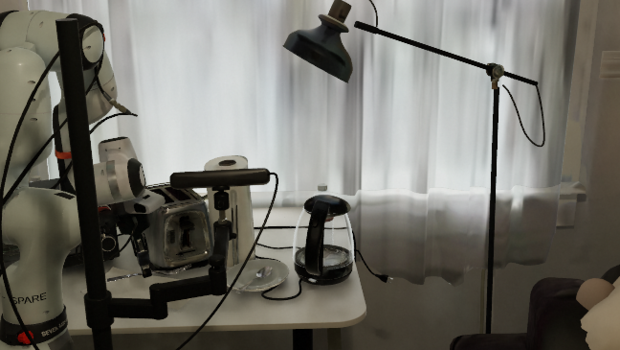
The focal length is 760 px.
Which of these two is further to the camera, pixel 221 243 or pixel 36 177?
pixel 36 177

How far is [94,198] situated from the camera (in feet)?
3.760

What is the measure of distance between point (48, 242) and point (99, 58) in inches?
13.69

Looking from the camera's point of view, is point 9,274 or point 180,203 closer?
point 9,274

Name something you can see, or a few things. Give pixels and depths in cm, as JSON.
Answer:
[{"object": "lamp", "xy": [498, 73], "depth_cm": 229.5}, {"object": "glass kettle", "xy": [333, 231], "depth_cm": 192.8}]

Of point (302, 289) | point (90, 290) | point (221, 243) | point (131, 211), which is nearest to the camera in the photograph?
point (90, 290)

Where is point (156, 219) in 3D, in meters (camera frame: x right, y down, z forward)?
(-0.405, 0.116, 2.008)

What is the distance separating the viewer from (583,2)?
2.466m

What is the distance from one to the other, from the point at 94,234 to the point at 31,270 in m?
0.288

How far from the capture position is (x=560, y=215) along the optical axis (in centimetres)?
268.9

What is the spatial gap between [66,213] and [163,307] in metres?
0.284

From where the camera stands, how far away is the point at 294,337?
217.8 centimetres

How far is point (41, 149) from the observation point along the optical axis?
1343mm

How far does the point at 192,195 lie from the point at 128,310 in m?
0.930

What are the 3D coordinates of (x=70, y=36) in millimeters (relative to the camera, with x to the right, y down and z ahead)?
(-333, -192, 1064)

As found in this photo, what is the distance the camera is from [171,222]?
201.3 cm

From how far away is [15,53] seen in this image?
4.333ft

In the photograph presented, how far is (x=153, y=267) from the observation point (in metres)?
2.057
